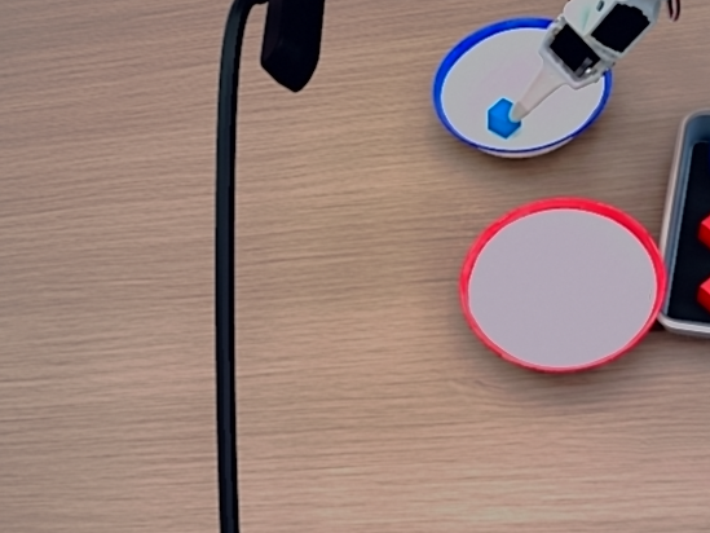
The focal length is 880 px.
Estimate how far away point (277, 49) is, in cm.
46.8
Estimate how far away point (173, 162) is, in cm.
76.5
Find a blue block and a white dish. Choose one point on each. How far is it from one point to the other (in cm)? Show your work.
Blue block: pixel (497, 111), depth ≈ 69.0 cm
White dish: pixel (517, 302), depth ≈ 63.4 cm
Offset across the image ≈ 15.6 cm
Depth offset = 69.0 − 63.4 = 5.6 cm
Distance = √(offset across the image² + depth offset²) = √(15.6² + 5.6²) = 16.6 cm
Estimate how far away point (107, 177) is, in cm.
77.0
